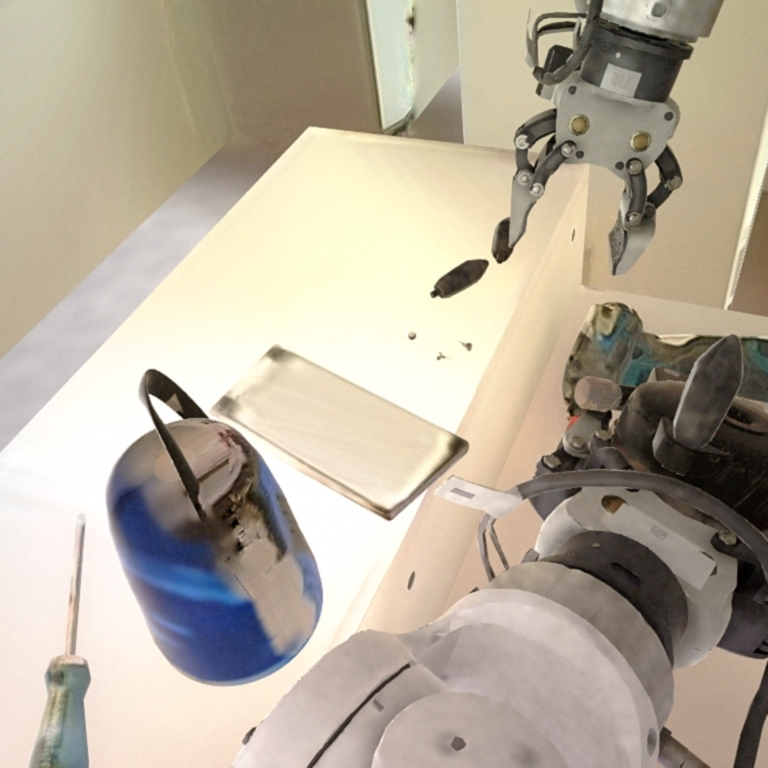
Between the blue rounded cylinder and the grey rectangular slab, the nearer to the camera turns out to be the blue rounded cylinder.
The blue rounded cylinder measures 8.2 centimetres across.
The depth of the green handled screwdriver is 40.3 centimetres.
